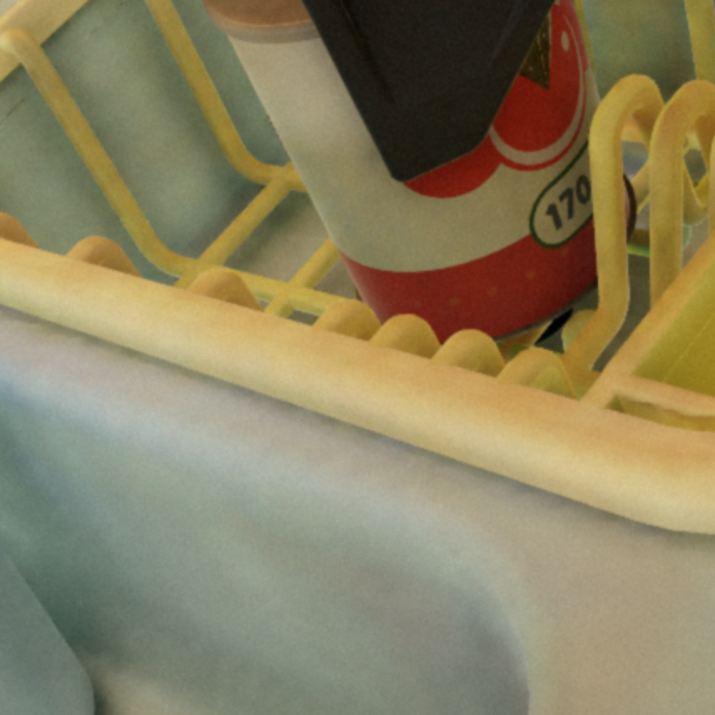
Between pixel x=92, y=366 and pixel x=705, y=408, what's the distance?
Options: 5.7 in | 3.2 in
3.2 in
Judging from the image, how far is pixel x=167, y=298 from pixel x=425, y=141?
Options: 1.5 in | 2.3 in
1.5 in
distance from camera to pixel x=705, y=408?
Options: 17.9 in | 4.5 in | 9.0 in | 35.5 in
4.5 in
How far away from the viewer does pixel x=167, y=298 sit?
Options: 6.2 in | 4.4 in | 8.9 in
6.2 in
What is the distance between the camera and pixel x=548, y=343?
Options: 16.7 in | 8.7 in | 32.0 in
8.7 in
